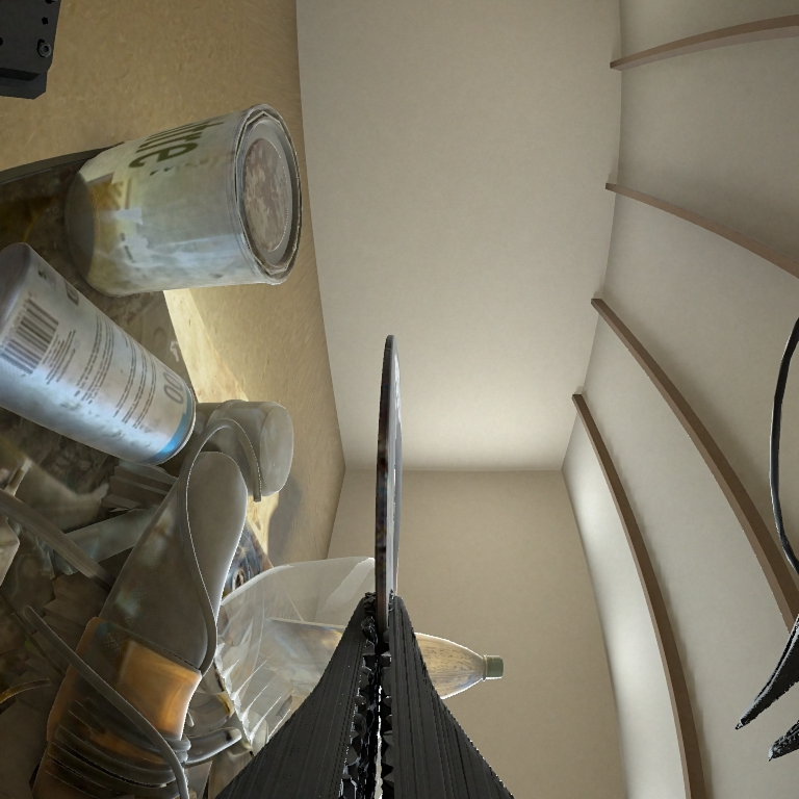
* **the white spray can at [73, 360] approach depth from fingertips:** 68 mm
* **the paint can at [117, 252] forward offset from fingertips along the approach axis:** 140 mm
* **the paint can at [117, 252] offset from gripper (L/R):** left: 156 mm
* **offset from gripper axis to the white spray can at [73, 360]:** left: 136 mm; up: 43 mm
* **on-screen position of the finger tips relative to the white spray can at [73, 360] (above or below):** below
